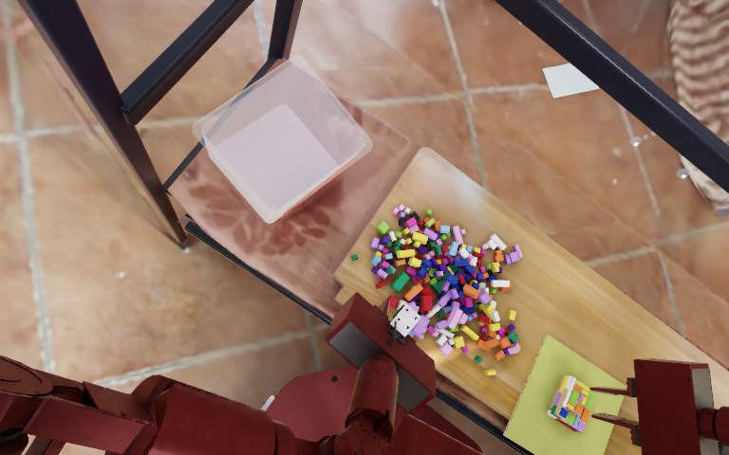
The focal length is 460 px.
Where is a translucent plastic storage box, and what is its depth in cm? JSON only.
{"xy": [267, 146], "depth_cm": 76.3}
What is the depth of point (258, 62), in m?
1.28
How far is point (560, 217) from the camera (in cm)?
146.0
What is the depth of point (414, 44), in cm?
143.1
